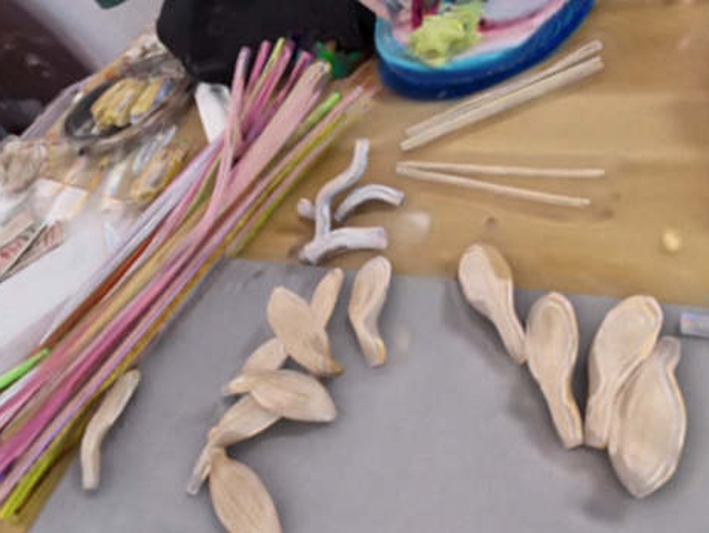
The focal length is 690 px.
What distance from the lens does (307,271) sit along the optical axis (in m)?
0.408

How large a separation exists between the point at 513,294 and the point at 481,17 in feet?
0.722

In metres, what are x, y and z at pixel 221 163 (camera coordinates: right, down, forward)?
(-0.082, -0.066, 0.425)

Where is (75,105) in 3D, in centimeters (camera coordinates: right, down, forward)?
(-27.3, -16.2, 67.3)

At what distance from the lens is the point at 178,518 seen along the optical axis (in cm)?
34.9

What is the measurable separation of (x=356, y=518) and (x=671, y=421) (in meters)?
0.134

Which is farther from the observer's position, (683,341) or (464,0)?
(464,0)

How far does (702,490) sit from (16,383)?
1.133 feet

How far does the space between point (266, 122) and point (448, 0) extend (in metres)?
0.162

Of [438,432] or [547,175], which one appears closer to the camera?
[438,432]

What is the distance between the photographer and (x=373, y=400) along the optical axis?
334 millimetres

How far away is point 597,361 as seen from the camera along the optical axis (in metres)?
0.281

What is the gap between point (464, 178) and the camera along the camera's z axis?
39.1cm

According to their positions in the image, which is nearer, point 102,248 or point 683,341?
point 683,341

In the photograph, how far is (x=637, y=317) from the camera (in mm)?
285

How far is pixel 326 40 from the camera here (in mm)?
485

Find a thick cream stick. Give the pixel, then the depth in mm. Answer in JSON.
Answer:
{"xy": [438, 129], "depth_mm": 424}

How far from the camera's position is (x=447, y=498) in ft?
0.953

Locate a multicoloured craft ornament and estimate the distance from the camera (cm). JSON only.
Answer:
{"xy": [433, 19], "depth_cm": 44.7}
